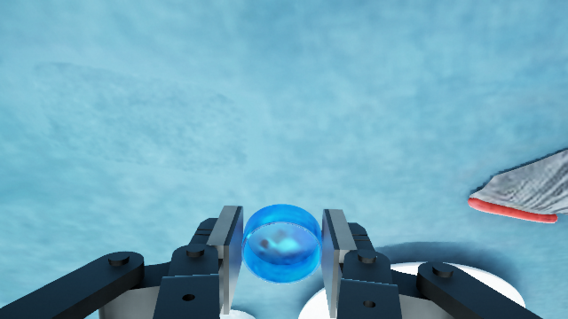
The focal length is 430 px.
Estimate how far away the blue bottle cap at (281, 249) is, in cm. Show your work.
Actual size ~ 3.2 cm
Endpoints: (281, 203), (281, 284)
Apparent size = 284 - 203 = 81 px
Distance = focal length * actual size / apparent size = 430 * 3.2 / 81 = 17.0 cm
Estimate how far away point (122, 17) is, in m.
0.219
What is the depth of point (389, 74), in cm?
23.8
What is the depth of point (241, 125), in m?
0.265
